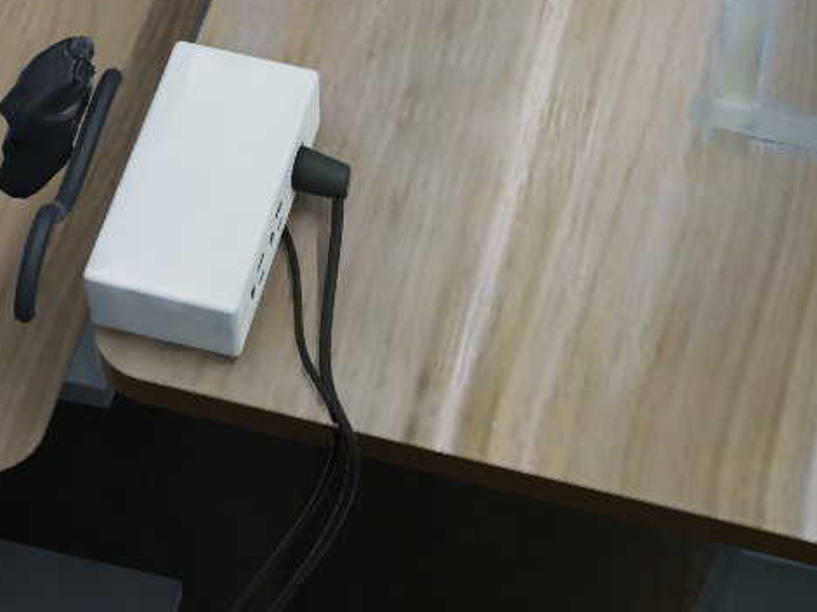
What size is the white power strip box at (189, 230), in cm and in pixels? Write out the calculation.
True size ≈ 14.3 cm
Edges: (153, 338), (250, 57)
Apparent size = sqrt((250 - 153)^2 + (338 - 57)^2) = 297 px
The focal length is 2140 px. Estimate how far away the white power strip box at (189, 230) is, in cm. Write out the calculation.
Distance = focal length * true size / apparent size = 2140 * 14.3 / 297 = 103.0 cm
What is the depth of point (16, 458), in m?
1.080
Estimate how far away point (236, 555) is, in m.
1.867
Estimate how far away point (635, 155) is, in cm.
105.9
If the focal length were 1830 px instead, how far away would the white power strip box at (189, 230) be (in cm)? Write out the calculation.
Distance = focal length * true size / apparent size = 1830 * 14.3 / 297 = 88.1 cm
